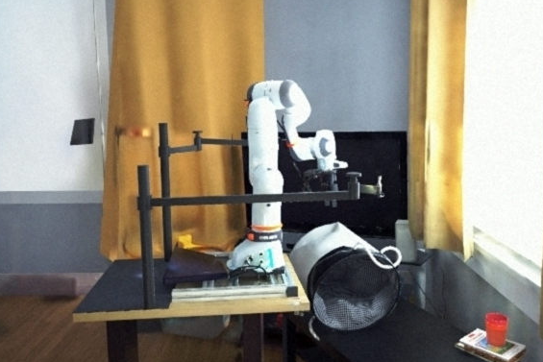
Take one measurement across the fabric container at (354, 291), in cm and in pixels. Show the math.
True span ≈ 51.8 cm
Edges: (334, 222), (366, 329)
Apparent span = √((366 - 334)² + (329 - 222)²) = 112 px
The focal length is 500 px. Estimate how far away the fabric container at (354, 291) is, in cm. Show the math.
Distance = focal length · true span / apparent span = 500 · 51.8 / 112 = 231.2 cm
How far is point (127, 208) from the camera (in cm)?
335.5
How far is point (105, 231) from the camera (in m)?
3.47
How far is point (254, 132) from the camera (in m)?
1.84
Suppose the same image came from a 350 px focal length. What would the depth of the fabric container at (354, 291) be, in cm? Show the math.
Distance = focal length · true span / apparent span = 350 · 51.8 / 112 = 161.9 cm
